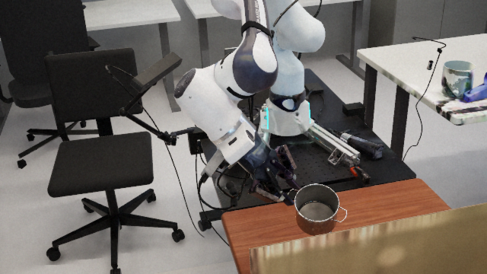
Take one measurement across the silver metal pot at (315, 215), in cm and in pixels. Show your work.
Real size ≈ 9.9 cm
Edge pixels: (296, 215), (339, 201)
Size in pixels = √((339 − 296)² + (215 − 201)²) = 45 px
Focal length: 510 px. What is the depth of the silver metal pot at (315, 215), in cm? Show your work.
Depth = focal length × real size ÷ size in pixels = 510 × 9.9 ÷ 45 = 112.2 cm
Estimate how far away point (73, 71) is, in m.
2.354
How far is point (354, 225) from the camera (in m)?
1.313
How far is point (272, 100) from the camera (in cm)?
162.5
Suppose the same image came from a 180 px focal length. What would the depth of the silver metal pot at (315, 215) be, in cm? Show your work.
Depth = focal length × real size ÷ size in pixels = 180 × 9.9 ÷ 45 = 39.6 cm
